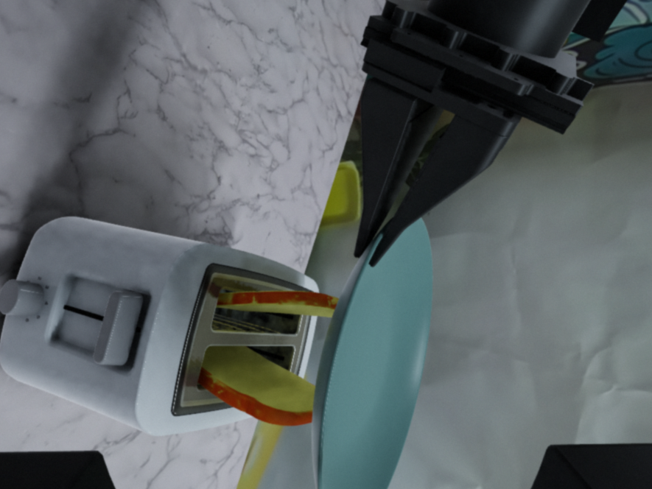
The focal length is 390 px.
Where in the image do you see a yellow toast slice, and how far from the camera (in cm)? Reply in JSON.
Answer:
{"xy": [323, 305], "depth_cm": 28.8}

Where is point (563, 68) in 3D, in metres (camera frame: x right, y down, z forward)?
(0.084, -0.062, 0.142)

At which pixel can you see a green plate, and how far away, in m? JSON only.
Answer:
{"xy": [384, 367], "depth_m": 0.273}

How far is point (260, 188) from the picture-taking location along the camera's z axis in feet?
1.921

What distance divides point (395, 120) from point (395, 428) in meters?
0.220

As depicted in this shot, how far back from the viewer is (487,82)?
0.133 metres

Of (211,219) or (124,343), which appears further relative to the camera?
(211,219)

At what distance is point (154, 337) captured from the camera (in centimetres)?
23.4

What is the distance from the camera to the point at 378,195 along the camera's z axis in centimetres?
17.1

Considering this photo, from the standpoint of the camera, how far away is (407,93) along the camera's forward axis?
0.493 ft

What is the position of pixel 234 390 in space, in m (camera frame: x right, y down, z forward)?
(-0.063, 0.101, 0.266)

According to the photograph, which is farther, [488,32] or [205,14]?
[205,14]

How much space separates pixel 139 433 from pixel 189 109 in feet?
1.225

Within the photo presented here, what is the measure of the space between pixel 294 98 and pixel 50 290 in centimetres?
47.2

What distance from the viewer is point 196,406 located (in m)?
0.269

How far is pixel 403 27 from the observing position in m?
0.147

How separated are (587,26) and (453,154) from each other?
13.3 cm

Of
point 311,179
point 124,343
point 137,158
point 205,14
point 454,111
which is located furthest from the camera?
point 311,179

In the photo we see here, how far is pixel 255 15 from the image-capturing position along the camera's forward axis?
0.534 m
